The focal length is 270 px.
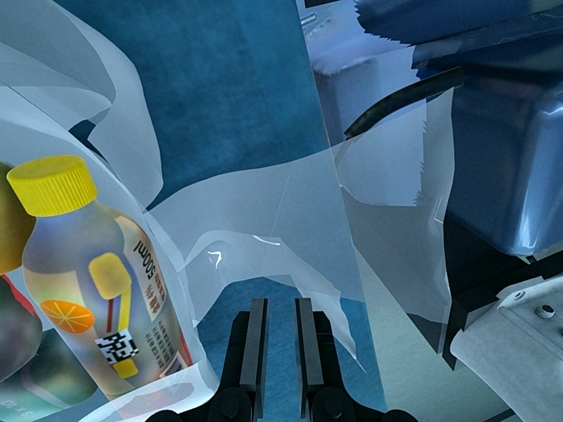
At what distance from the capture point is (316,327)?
10.8 centimetres

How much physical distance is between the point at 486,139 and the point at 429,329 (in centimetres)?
32.3

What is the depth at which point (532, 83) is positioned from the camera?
8.58 inches

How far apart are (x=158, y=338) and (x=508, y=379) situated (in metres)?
0.402

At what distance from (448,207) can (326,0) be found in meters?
0.329

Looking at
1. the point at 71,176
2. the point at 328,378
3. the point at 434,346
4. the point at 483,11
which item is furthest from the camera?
the point at 434,346

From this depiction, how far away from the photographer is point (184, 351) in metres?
0.215

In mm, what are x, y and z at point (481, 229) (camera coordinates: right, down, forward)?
(240, 23, 329)

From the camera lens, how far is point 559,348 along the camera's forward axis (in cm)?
30.6

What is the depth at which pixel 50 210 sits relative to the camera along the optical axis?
0.123 meters

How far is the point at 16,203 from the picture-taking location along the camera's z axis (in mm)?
136

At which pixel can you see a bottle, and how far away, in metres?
(142,342), 0.167 metres

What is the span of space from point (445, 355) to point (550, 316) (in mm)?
172

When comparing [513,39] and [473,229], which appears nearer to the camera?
[513,39]

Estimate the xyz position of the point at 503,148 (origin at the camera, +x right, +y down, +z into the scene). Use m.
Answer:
(0.204, -0.057, 0.252)

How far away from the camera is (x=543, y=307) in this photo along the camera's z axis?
335 mm

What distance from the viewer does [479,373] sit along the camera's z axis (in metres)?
0.369

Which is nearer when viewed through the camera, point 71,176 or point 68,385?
point 71,176
